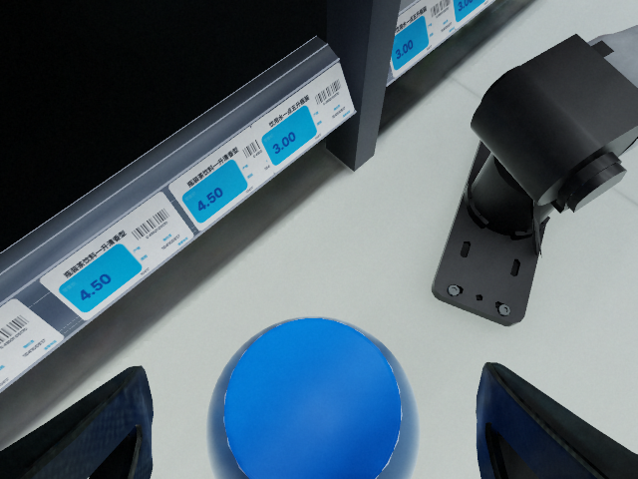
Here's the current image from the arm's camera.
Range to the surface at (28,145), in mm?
290 mm.
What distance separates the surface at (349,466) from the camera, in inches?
3.9 in.
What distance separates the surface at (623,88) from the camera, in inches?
9.8 in.
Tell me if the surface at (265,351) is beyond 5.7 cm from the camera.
Yes.
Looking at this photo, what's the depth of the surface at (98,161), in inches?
11.2 in.
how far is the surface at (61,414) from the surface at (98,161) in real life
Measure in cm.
24.3 cm.
